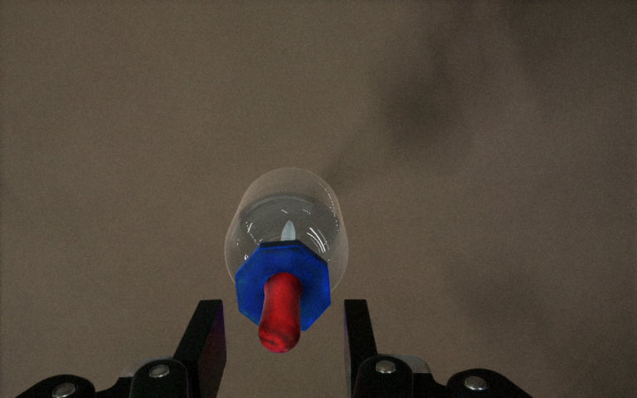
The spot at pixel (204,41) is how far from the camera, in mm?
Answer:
approximately 263 mm
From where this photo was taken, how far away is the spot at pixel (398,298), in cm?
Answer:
approximately 30.2 cm
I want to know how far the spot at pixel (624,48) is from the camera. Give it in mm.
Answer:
approximately 270 mm
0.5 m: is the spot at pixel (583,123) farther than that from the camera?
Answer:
no
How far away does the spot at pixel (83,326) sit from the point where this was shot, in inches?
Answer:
approximately 11.9 in
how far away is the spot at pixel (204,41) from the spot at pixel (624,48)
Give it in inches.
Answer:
approximately 8.5 in
